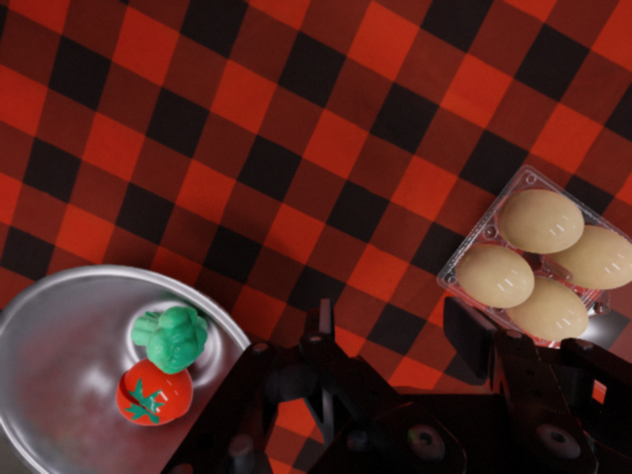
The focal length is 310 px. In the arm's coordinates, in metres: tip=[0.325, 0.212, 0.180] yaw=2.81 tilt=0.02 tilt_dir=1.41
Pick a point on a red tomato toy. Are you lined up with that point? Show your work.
Red tomato toy: at (154, 392)
Spot straight below the gripper: (361, 257)
Offset right in the picture ≈ -0.170 m
Offset up in the picture ≈ -0.096 m
Picture right, in the arm's axes = (cos(yaw), sin(yaw)) = (cos(2.81), sin(2.81)) = (-0.946, 0.326)
Picture up, in the arm's axes = (-sin(yaw), cos(yaw)) = (-0.326, -0.946)
Move = offset right × picture right + offset up × picture up = -0.170 × (-0.946, 0.326) + (-0.096) × (-0.326, -0.946) = (0.192, 0.035) m
Target = tip + move = (0.325, 0.212) + (0.192, 0.035) = (0.517, 0.247) m
Length of the move = √(0.192² + 0.035²) = 0.195 m
Lined up (within 0.02 m)? 0.195 ≥ 0.02, so no
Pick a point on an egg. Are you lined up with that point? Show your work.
Egg: at (517, 215)
Spot straight below the gripper: (361, 257)
Offset right in the picture ≈ 0.099 m
Offset up in the picture ≈ 0.041 m
Picture right, in the arm's axes = (cos(yaw), sin(yaw)) = (cos(2.81), sin(2.81)) = (-0.946, 0.326)
Picture up, in the arm's axes = (-sin(yaw), cos(yaw)) = (-0.326, -0.946)
Move = offset right × picture right + offset up × picture up = 0.099 × (-0.946, 0.326) + 0.041 × (-0.326, -0.946) = (-0.107, -0.007) m
Target = tip + move = (0.325, 0.212) + (-0.107, -0.007) = (0.218, 0.205) m
Length of the move = √((-0.107)² + (-0.007)²) = 0.107 m
Lined up (within 0.02 m)? 0.107 ≥ 0.02, so no
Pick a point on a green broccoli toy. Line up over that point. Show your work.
Green broccoli toy: at (176, 341)
Spot straight below the gripper: (361, 257)
Offset right in the picture ≈ -0.147 m
Offset up in the picture ≈ -0.050 m
Picture right, in the arm's axes = (cos(yaw), sin(yaw)) = (cos(2.81), sin(2.81)) = (-0.946, 0.326)
Picture up, in the arm's axes = (-sin(yaw), cos(yaw)) = (-0.326, -0.946)
Move = offset right × picture right + offset up × picture up = -0.147 × (-0.946, 0.326) + (-0.050) × (-0.326, -0.946) = (0.155, -0.001) m
Target = tip + move = (0.325, 0.212) + (0.155, -0.001) = (0.480, 0.211) m
Length of the move = √(0.155² + (-0.001)²) = 0.155 m
Lined up before moving (within 0.02 m)? 0.155 ≥ 0.02, so no
